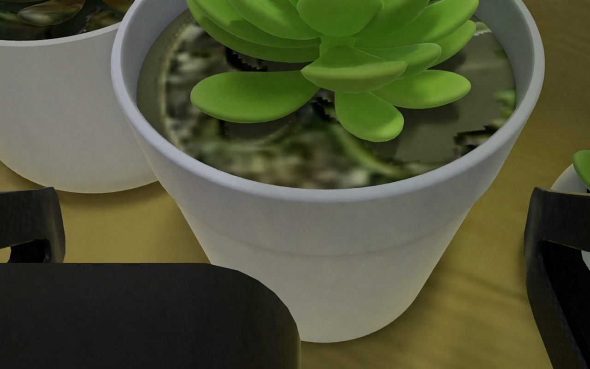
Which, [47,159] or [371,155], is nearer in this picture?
[371,155]

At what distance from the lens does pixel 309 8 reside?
0.334ft

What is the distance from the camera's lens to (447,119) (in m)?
0.124

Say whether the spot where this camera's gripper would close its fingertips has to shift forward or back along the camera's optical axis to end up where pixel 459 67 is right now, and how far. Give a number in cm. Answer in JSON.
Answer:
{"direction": "forward", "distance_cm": 2.0}

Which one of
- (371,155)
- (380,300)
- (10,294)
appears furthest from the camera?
(380,300)

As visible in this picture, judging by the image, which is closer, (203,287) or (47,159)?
(203,287)

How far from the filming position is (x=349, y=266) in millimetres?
123

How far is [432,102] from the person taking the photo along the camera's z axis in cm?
11.8

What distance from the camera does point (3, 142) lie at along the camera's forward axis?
0.617 feet

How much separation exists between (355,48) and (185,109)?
0.039m

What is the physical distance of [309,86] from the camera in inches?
5.09

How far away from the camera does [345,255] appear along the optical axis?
117 mm

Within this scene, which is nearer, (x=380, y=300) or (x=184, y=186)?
(x=184, y=186)

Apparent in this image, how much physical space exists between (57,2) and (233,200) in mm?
118

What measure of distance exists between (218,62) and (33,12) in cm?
6.8

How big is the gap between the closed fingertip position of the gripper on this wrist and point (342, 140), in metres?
0.021

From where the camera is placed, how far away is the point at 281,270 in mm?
127

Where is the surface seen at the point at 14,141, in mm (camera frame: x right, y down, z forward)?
(-89, -14, 185)

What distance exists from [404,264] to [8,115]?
126 millimetres

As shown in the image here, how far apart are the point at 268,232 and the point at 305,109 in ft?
0.104

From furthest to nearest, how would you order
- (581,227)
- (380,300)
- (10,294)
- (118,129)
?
1. (118,129)
2. (380,300)
3. (581,227)
4. (10,294)

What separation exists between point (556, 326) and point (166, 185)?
7.9 centimetres

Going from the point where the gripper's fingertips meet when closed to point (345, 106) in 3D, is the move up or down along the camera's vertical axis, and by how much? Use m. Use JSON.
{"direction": "up", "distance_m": 0.023}

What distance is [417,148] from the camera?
4.69 inches

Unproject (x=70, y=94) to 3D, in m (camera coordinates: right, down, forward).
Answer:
(-0.065, -0.026, 0.167)

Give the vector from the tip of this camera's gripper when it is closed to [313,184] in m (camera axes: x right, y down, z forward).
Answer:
(0.005, -0.007, 0.000)

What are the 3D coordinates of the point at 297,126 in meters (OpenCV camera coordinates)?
(0.000, -0.012, 0.124)
